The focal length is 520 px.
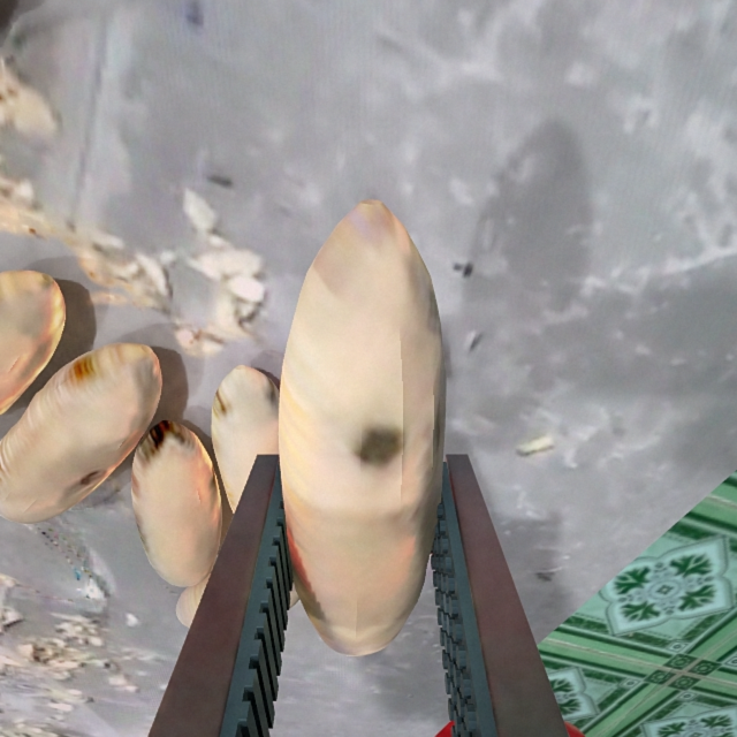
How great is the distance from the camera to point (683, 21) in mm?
123

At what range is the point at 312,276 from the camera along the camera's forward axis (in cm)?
7.8

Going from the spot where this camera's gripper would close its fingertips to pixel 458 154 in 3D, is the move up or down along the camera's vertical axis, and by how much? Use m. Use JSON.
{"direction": "up", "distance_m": 0.087}

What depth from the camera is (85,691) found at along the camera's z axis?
0.29 metres

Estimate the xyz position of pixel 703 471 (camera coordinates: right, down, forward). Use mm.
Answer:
(128, 39, 200)

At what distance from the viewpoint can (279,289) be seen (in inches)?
6.30

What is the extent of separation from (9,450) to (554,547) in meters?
0.21

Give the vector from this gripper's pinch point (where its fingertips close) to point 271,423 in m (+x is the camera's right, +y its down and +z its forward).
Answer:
(-0.029, -0.013, 0.049)

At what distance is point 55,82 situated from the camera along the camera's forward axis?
0.427ft

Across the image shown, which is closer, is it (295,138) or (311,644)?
(295,138)

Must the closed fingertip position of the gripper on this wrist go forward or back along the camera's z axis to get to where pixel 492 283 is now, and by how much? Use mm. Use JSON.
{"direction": "forward", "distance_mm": 44}

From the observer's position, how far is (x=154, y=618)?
0.25 metres

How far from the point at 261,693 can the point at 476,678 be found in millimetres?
33

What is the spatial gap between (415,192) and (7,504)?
0.16 meters

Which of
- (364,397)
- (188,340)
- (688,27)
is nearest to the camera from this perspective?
(364,397)

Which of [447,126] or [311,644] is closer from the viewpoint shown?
[447,126]

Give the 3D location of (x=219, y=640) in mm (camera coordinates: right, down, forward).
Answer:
(-22, 40, 76)

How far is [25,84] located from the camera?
0.13 meters

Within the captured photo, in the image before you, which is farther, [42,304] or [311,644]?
[311,644]

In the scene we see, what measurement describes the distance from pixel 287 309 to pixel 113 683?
251 mm

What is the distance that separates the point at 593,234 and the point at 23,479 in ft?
0.62

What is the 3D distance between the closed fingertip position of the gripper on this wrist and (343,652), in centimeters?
3.5

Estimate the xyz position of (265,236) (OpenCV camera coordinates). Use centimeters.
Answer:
(-3.0, -3.8, 15.1)

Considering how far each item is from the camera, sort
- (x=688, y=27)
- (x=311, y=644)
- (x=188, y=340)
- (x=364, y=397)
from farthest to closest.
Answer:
(x=311, y=644) → (x=188, y=340) → (x=688, y=27) → (x=364, y=397)

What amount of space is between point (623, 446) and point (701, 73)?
0.12 metres

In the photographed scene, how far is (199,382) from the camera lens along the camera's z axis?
0.18 m

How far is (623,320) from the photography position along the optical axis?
16.6 centimetres
